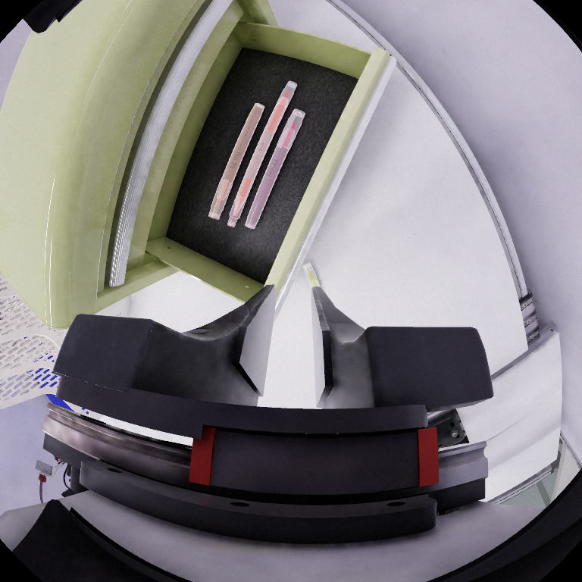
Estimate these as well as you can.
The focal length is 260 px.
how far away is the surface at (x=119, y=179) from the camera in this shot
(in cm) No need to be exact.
The camera is 13 centimetres from the surface at (x=119, y=179).
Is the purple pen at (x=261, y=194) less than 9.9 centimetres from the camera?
no
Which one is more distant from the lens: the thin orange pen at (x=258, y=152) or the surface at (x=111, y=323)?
The thin orange pen at (x=258, y=152) is the more distant one.
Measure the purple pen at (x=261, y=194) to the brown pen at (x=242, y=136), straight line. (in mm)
Around 60 millimetres, point to point.
